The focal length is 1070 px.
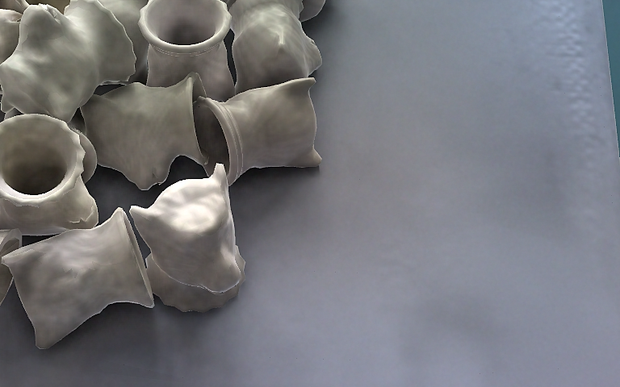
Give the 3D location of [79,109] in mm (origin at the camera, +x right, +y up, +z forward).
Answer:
(-62, 23, 285)

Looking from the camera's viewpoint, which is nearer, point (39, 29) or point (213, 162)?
point (39, 29)

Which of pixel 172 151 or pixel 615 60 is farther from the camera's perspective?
pixel 615 60

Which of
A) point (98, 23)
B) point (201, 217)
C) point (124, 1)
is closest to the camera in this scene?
point (201, 217)

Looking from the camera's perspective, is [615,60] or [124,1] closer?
[124,1]

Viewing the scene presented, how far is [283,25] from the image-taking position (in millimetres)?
300

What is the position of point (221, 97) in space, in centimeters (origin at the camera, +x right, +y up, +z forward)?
(-2.5, 2.8, 30.4)

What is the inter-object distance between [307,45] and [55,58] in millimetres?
77

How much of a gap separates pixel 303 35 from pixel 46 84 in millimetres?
80

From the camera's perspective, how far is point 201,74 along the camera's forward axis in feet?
0.96

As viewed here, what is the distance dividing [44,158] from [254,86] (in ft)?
0.21

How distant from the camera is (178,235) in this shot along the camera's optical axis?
9.70 inches

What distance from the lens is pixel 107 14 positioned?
274 mm

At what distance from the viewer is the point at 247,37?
0.30m

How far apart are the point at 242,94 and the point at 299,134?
1.8 cm

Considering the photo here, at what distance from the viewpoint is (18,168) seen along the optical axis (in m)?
0.27

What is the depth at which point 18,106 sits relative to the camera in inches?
10.73

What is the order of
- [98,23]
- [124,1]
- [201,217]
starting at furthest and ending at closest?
[124,1] > [98,23] > [201,217]

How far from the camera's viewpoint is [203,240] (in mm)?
247

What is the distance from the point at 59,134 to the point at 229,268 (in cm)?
5.4

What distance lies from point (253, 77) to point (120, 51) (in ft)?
0.13

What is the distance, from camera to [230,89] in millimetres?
303

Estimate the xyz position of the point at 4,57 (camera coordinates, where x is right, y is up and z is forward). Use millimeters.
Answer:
(-82, 37, 287)
